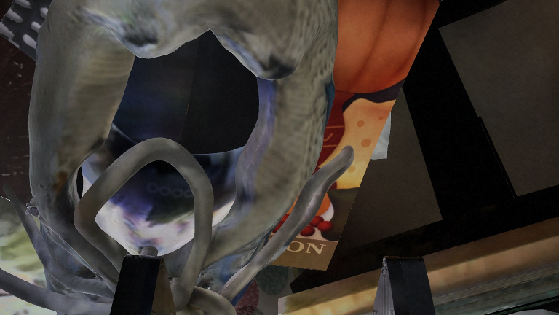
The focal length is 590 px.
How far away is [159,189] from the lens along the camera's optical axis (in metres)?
0.190

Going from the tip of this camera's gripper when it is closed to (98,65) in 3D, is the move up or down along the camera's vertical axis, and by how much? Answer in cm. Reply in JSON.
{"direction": "up", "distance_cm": 4.6}

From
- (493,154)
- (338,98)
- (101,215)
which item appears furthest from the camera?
(493,154)

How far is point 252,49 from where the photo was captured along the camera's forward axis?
0.123 m

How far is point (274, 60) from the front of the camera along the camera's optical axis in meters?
0.126

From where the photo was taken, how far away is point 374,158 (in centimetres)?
65.6

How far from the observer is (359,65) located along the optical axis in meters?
0.250

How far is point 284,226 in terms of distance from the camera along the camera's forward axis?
185 mm

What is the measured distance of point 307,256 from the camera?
0.333 m

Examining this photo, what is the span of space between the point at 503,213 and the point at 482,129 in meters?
0.185

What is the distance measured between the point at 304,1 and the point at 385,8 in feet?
0.378

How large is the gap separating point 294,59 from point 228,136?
0.111 metres

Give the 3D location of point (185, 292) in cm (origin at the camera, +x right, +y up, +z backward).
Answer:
(-2.7, -3.9, -17.3)

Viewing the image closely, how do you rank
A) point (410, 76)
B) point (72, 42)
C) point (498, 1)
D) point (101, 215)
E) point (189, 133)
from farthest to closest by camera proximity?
point (498, 1), point (410, 76), point (189, 133), point (101, 215), point (72, 42)

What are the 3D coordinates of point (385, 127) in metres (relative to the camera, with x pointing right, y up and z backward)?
(0.112, 0.032, -0.626)

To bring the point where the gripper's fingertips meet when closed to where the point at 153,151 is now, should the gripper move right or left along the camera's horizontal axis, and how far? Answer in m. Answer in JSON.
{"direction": "left", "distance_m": 0.031}

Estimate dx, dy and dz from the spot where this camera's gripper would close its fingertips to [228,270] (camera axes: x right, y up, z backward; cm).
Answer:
(-1.9, -2.2, -12.4)

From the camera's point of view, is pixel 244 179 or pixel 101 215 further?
pixel 101 215

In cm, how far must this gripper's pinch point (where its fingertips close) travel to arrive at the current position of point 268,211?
5.4

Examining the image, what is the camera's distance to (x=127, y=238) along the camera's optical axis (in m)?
0.215

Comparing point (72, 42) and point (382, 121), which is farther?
point (382, 121)

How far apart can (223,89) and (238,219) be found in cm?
6.3

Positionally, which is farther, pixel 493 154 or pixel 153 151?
pixel 493 154

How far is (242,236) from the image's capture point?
17.2 cm

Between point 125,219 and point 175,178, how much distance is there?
0.104 feet

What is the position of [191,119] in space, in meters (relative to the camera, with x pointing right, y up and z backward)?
(-0.035, 0.015, -0.232)

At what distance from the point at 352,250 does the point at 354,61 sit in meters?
0.643
